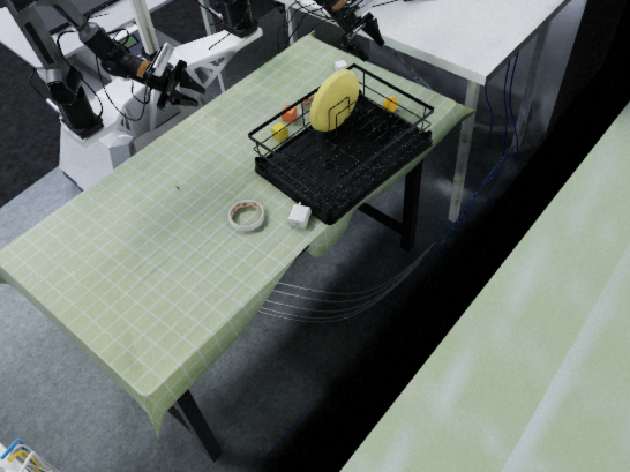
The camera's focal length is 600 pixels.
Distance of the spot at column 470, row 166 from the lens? Maybe 2.53m.
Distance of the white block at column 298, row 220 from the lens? Maybe 1.49m.
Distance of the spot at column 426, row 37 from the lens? Maybe 1.87m.
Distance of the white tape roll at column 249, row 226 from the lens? Maybe 1.50m.
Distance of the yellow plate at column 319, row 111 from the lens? Maybe 1.59m.
